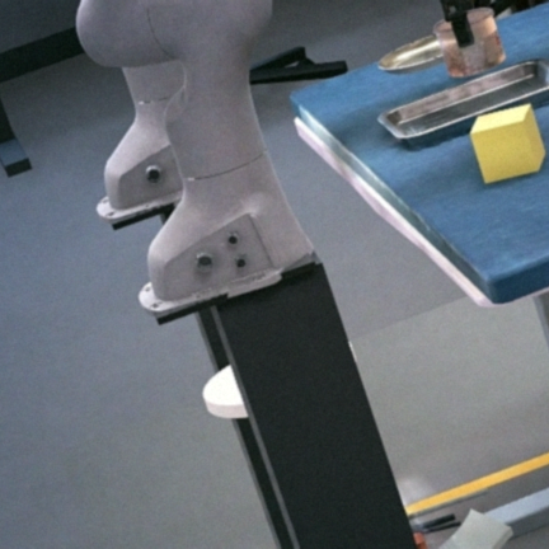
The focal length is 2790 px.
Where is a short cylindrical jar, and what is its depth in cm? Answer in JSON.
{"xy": [459, 57], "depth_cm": 361.0}
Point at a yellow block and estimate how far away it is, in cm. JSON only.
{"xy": [501, 145], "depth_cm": 347.6}
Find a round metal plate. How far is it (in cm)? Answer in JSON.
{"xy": [407, 59], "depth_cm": 386.1}
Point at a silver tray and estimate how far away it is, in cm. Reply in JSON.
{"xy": [422, 116], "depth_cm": 389.5}
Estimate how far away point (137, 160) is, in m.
3.848
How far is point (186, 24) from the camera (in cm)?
328.9
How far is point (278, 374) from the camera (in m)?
3.424
